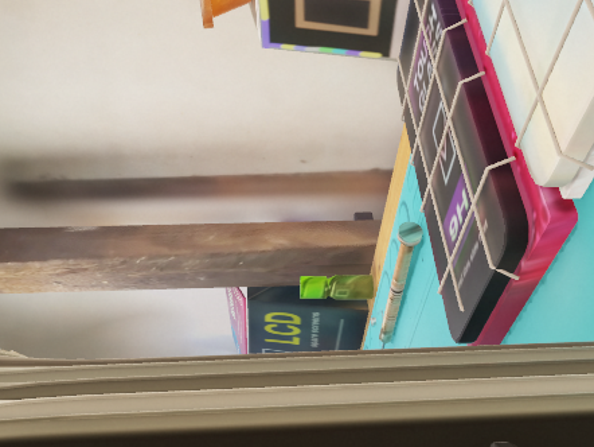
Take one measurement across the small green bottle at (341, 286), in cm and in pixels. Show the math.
Actual size ≈ 5.9 cm
Endpoints: (301, 286), (373, 286)
Size in pixels = 373 - 301 = 72 px
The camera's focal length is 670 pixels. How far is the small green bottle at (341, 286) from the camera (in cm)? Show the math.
Depth = focal length * actual size / size in pixels = 670 * 5.9 / 72 = 54.9 cm
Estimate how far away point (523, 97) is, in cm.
21.0
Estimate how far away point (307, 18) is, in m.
0.36
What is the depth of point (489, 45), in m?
0.24
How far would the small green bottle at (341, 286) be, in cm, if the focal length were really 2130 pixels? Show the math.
Depth = focal length * actual size / size in pixels = 2130 * 5.9 / 72 = 174.5 cm
